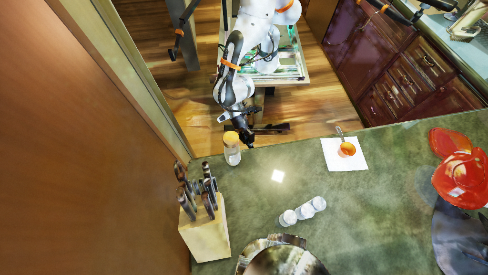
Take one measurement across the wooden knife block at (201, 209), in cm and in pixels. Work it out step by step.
Real size ≈ 12.7 cm
Edge pixels: (179, 212), (224, 206)
Size in pixels = sqrt((224 - 179)^2 + (212 - 206)^2) = 45 px
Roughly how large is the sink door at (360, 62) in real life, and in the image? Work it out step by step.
Real size ≈ 56.9 cm
Edge pixels: (343, 83), (383, 35)
Size in pixels = sqrt((383 - 343)^2 + (83 - 35)^2) = 62 px
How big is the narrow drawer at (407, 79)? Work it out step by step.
Real size ≈ 35.8 cm
Edge pixels: (394, 62), (423, 99)
Size in pixels = sqrt((423 - 394)^2 + (99 - 62)^2) = 47 px
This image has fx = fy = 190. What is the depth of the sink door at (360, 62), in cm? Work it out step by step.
Distance from the camera = focal length * real size / size in pixels = 190 * 56.9 / 62 = 174.4 cm
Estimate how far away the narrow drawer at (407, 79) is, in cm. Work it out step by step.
Distance from the camera = focal length * real size / size in pixels = 190 * 35.8 / 47 = 144.7 cm
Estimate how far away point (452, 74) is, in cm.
111.0
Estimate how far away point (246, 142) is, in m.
0.854
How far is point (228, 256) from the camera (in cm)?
58.0
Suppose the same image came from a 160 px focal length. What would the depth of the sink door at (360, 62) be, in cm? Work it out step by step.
Distance from the camera = focal length * real size / size in pixels = 160 * 56.9 / 62 = 146.8 cm
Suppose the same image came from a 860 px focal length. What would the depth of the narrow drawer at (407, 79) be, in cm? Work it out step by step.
Distance from the camera = focal length * real size / size in pixels = 860 * 35.8 / 47 = 655.1 cm
